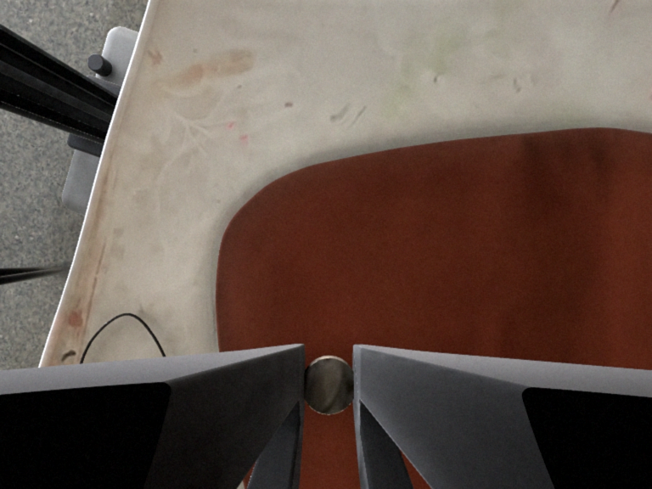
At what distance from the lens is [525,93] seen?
4.32 inches

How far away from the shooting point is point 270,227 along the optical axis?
10.7 cm

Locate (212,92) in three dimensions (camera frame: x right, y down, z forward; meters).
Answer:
(-0.041, -0.056, 0.111)

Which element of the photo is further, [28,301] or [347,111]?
[28,301]

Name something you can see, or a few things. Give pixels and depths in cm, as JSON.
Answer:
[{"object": "shiny round disc", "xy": [334, 375], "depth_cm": 7.1}]

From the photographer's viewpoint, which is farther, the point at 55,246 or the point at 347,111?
the point at 55,246

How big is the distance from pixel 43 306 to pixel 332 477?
1225 millimetres

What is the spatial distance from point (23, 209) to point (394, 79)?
1258mm

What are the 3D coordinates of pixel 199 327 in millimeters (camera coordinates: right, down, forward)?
(-48, 32, 116)

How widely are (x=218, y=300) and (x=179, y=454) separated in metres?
0.10

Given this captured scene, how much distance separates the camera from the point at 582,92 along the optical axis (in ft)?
0.36

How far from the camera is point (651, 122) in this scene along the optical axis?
11.0 cm

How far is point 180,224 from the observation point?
0.373ft

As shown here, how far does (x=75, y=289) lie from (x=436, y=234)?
0.445 ft

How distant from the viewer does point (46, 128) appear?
914mm

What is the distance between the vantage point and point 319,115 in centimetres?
11.1

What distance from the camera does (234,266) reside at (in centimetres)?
10.7
